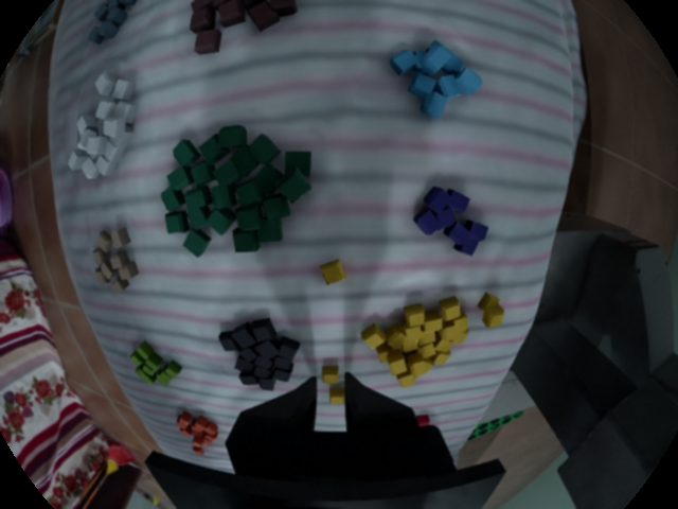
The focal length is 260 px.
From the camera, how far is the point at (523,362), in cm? It's 40.2cm away.
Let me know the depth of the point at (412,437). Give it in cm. It's roughly 6.7cm from the lens.
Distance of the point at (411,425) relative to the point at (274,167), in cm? ~11.8cm
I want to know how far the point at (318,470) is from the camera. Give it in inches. It's about 2.3in away.
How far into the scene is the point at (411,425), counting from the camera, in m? The depth is 0.073m.
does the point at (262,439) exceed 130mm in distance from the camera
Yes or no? no
